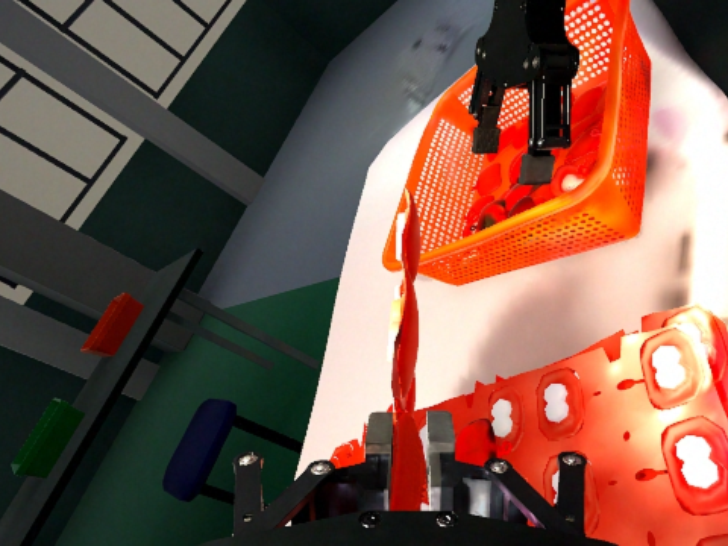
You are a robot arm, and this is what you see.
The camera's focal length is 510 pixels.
The camera sees point column 364, row 247 at a depth of 831mm.
In this photo, of the orange basket near column 596, row 203 and point column 662, row 480, the one closer to the camera is point column 662, row 480.
The camera's distance to point column 466, row 114 comes out to 670mm.
Depth-wise, of point column 329, row 446 and point column 439, row 423, the nearer is point column 439, row 423.
The distance of point column 439, row 423 from the orange basket near column 596, row 203 is about 288mm.
The straight-line distance between point column 466, row 114 and point column 329, row 446 is 458mm.
